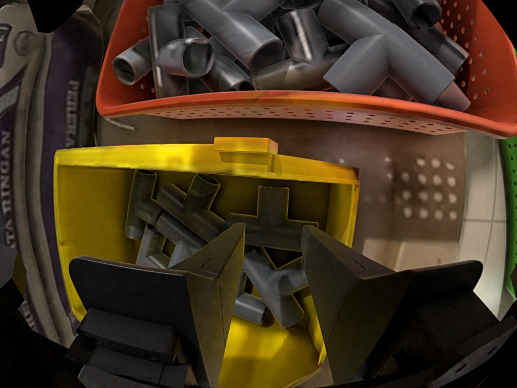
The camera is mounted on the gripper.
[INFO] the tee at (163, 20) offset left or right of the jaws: left by 6.7 centimetres
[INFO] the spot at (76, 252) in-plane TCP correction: left by 16.2 centimetres, down by 4.3 centimetres
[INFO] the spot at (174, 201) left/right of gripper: left
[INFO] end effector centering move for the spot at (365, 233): right by 7.1 centimetres, down by 2.4 centimetres
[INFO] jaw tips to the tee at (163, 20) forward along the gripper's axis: 4.4 centimetres
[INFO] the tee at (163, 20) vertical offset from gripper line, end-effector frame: up by 12.1 centimetres
